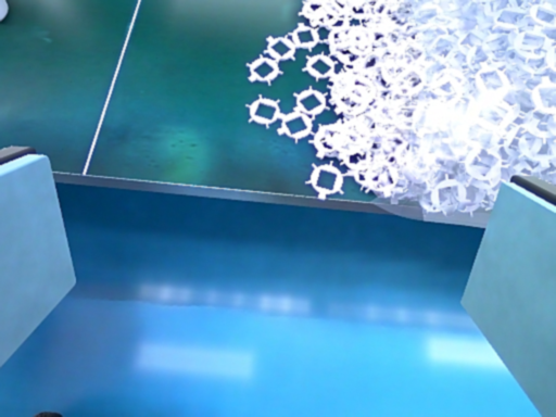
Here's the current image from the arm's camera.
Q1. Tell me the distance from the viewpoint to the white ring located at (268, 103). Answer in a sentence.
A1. It's 44 centimetres away.

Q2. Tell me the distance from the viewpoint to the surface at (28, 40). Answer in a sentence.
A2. It's 47 centimetres away.

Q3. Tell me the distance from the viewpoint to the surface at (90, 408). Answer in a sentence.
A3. It's 98 centimetres away.

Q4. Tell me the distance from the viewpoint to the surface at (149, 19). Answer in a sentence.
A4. It's 49 centimetres away.

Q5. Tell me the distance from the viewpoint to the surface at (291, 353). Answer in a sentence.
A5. It's 105 centimetres away.

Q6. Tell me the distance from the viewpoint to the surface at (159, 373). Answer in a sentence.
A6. It's 102 centimetres away.

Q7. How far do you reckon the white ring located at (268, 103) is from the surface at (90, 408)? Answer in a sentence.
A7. It comes to 103 centimetres.

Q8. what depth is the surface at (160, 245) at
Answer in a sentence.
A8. The surface at (160, 245) sits about 115 centimetres away.

